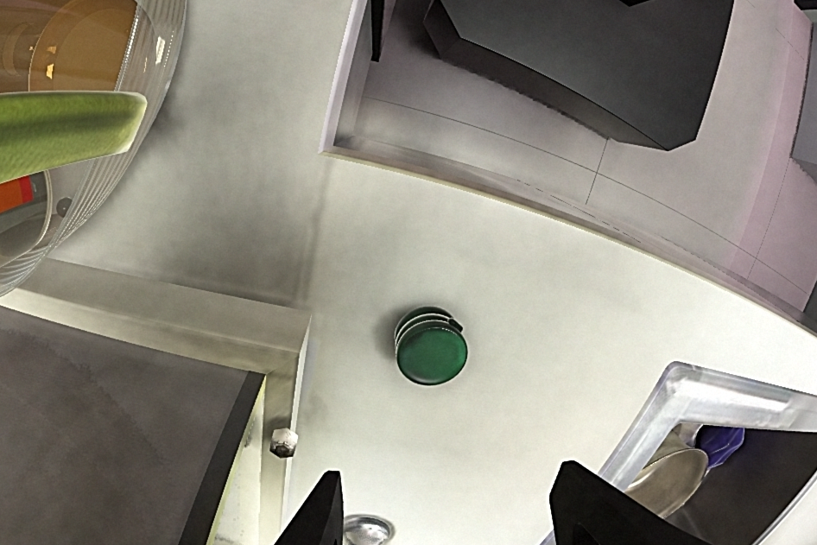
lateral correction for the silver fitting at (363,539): Left.
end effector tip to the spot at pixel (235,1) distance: 0.203 meters.
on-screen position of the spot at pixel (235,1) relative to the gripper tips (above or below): Above.
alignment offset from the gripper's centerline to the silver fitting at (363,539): Left 0.031 meters; down 0.198 meters.
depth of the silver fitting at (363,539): 0.275 meters.
